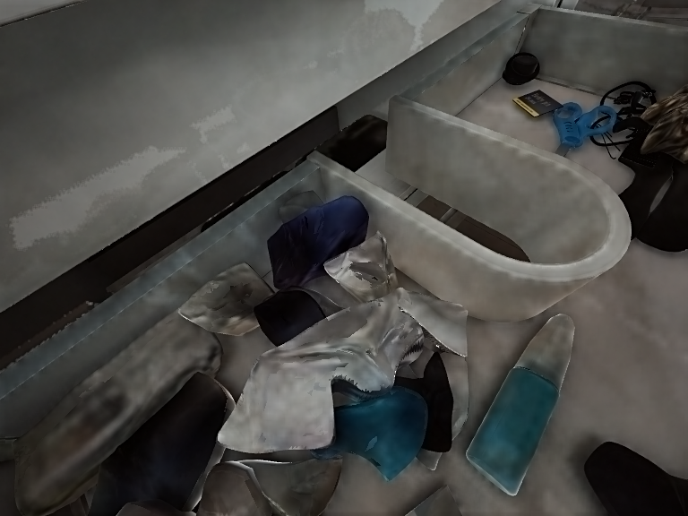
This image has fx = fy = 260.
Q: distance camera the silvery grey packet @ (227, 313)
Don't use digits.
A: One hundred seventy-five millimetres.
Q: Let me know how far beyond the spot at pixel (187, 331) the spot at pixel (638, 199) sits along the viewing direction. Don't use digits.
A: Sixty-eight millimetres.
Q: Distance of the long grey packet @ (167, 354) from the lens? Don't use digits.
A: One hundred sixty-eight millimetres.
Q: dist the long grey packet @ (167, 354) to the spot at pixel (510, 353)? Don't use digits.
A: Two hundred thirty-four millimetres.
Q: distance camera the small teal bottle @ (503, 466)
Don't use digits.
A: One hundred thirty-six millimetres.
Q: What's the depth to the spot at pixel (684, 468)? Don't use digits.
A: One hundred forty-nine millimetres.
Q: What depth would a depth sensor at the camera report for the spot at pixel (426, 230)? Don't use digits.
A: One hundred sixty-nine millimetres.
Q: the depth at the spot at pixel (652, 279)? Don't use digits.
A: Two hundred eight millimetres.
